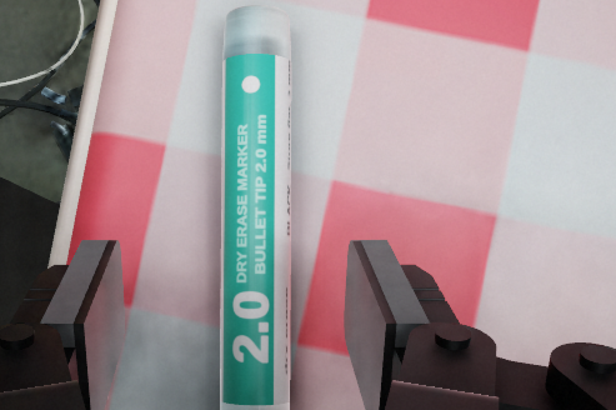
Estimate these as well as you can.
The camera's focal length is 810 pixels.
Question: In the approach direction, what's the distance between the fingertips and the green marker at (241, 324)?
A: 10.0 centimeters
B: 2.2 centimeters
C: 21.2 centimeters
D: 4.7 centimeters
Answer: B

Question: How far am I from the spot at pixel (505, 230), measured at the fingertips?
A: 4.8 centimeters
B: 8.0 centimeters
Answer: B

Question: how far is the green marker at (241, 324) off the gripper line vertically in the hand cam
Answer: Down: 1.8 centimeters

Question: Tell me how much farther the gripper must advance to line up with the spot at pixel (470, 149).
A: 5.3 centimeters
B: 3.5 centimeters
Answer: A

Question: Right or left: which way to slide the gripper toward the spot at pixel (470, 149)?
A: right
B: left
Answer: A

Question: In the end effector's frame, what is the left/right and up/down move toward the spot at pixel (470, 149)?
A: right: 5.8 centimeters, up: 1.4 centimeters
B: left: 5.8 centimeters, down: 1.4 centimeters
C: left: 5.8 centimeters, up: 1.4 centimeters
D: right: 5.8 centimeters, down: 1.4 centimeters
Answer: A

